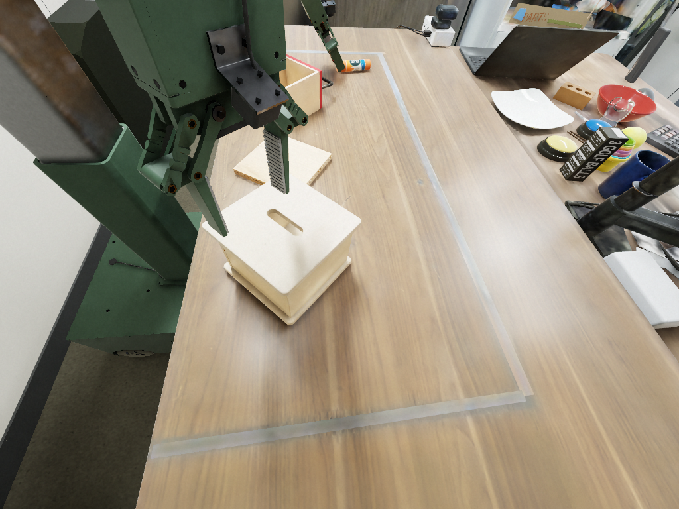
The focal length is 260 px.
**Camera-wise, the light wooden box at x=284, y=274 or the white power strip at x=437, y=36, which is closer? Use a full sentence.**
Of the light wooden box at x=284, y=274 and the white power strip at x=437, y=36, nearest the camera position is the light wooden box.

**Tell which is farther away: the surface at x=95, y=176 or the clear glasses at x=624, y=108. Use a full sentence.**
Comparing the clear glasses at x=624, y=108 and the surface at x=95, y=176, the more distant object is the clear glasses at x=624, y=108.

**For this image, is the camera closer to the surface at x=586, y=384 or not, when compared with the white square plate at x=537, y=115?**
yes

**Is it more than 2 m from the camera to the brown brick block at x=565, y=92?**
no

